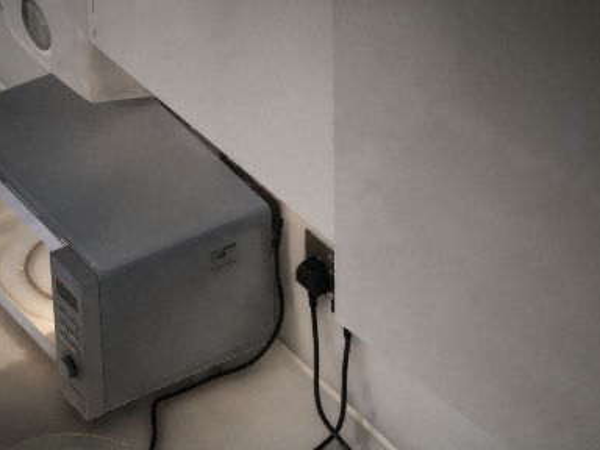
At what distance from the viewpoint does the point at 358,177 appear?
129.57 inches

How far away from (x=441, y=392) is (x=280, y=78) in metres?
0.417

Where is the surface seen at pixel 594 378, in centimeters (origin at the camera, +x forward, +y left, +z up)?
(310.3, -28.8, -15.0)

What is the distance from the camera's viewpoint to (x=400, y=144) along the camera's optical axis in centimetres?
320.3

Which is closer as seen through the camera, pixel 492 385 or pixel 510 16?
pixel 510 16

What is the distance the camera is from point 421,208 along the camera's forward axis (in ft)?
10.571

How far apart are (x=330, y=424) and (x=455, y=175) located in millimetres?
1131

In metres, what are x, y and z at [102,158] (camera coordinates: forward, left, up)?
(4.334, 0.269, 0.090)

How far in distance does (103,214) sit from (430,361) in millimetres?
1001

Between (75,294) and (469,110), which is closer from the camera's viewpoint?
(469,110)

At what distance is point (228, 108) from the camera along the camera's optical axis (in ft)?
11.941

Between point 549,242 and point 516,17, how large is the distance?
0.239m

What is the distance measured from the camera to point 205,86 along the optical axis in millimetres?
3668

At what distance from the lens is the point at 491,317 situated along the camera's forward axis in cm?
320.3

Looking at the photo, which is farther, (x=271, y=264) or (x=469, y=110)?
(x=271, y=264)

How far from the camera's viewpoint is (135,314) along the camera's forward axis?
165.57 inches

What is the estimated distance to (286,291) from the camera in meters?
4.343

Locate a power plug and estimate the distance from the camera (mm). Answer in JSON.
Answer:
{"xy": [311, 277], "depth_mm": 4208}

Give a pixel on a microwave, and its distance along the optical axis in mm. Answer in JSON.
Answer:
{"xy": [64, 174], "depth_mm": 4306}
